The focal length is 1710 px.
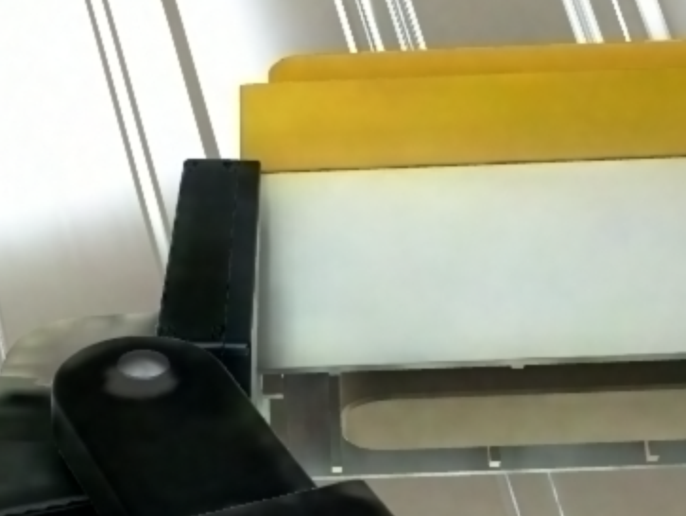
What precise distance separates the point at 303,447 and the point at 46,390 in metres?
0.057

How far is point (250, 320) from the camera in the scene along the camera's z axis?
0.414ft

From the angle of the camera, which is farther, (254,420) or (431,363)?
(431,363)

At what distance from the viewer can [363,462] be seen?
0.576 ft

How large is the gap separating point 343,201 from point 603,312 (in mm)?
25

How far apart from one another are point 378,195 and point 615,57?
0.028 meters

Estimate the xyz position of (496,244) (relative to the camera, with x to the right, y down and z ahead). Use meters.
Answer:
(0.014, -0.001, 0.152)

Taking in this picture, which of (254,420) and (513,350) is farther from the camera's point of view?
(513,350)

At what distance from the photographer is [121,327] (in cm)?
13.1

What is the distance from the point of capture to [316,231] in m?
0.153

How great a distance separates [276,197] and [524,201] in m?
0.022

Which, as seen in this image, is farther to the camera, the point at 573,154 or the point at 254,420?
the point at 573,154

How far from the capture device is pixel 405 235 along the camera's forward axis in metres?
0.153

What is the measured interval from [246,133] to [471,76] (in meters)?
0.022

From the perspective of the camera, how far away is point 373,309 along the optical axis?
150 millimetres

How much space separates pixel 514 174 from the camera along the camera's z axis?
0.155 meters

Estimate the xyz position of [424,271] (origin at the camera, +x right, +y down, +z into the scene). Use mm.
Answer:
(7, 1, 151)

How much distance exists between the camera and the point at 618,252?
5.99 inches

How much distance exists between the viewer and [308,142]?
6.18 inches

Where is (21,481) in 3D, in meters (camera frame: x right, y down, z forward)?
(-0.021, 0.015, 0.114)
